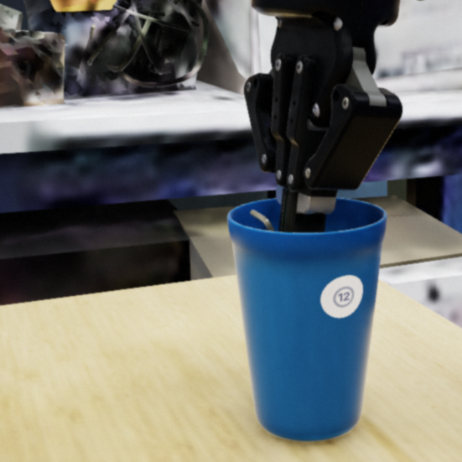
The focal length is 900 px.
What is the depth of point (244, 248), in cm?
45.6
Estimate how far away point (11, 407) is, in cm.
52.6
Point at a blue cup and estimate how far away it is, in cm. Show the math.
Location: (299, 327)
Opposite edges: (242, 319), (372, 319)
Size in pixels = 372 − 242 = 130 px
Physical size ≈ 6.9 cm
Distance from the camera = focal length × physical size / size in pixels = 900 × 6.9 / 130 = 47.8 cm
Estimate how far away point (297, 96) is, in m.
0.446
